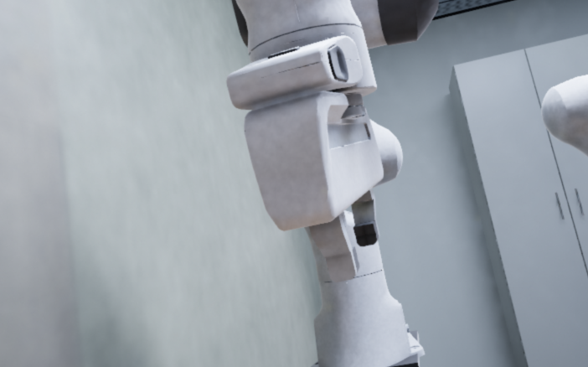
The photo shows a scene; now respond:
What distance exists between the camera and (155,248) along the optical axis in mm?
1169

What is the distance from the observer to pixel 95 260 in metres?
0.972

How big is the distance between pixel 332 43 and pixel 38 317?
0.760 m

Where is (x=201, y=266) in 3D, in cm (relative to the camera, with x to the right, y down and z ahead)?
(-24.8, 22.6, 136.1)

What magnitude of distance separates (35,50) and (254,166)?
853 mm

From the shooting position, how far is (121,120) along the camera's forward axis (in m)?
1.142

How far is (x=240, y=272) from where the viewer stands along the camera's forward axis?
1602 mm

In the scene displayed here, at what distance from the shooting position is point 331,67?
0.261 meters

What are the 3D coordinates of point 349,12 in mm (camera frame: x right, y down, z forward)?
(41, -122, 311)

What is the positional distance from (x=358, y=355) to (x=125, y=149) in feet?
2.422

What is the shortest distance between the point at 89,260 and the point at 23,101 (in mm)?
316

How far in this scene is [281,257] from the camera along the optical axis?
6.646 feet

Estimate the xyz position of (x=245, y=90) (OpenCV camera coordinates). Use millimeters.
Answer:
(-26, -55, 267)

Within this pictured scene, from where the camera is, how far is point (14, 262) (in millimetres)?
804

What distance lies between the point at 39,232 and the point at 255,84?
2.409 ft

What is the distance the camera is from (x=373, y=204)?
0.390m

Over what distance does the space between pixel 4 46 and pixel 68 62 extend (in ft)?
0.495

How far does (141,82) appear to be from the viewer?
4.128 ft
